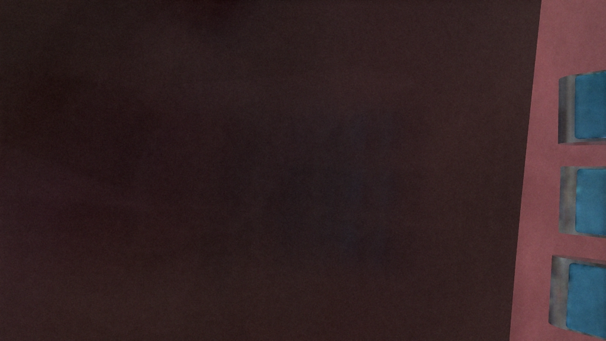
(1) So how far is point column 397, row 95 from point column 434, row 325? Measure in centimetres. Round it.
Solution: Roughly 10 cm.
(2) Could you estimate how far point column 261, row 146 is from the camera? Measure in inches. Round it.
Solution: Roughly 5 in.
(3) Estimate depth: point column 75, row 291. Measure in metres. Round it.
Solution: Roughly 0.11 m.
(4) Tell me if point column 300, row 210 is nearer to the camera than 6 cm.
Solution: Nope.
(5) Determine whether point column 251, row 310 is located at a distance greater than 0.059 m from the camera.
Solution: Yep.
